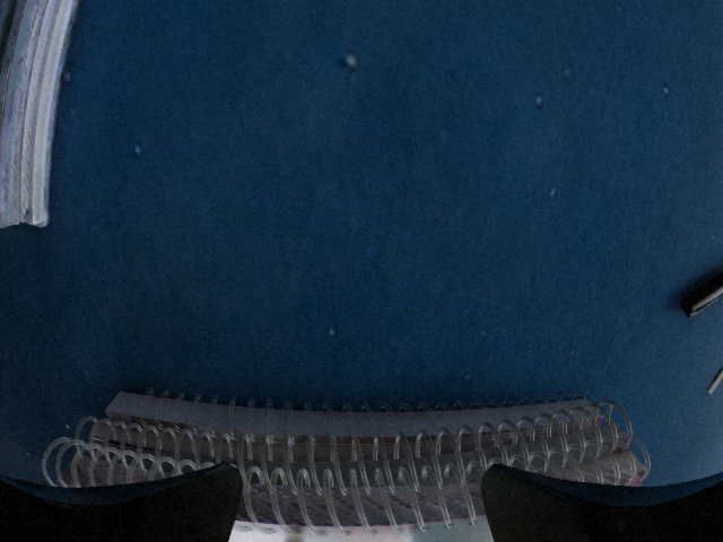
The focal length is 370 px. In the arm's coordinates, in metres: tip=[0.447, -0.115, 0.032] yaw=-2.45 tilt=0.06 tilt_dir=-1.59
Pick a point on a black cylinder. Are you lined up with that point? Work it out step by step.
Black cylinder: at (705, 295)
Spot straight below the gripper: (353, 344)
Error right in the image ≈ 0.229 m
Error up in the image ≈ 0.023 m
Image right, in the arm's axes = (cos(yaw), sin(yaw)) = (cos(-2.45), sin(-2.45)) = (-0.770, -0.638)
Image up, in the arm's axes = (-sin(yaw), cos(yaw)) = (0.638, -0.770)
Move = error right × image right + error up × image up = 0.229 × (-0.770, -0.638) + 0.023 × (0.638, -0.770) = (-0.162, -0.164) m
Goal = tip + move = (0.447, -0.115) + (-0.162, -0.164) = (0.285, -0.279) m
Distance to move = √((-0.162)² + (-0.164)²) = 0.231 m
Lined up (within 0.02 m)? 0.231 ≥ 0.02, so no
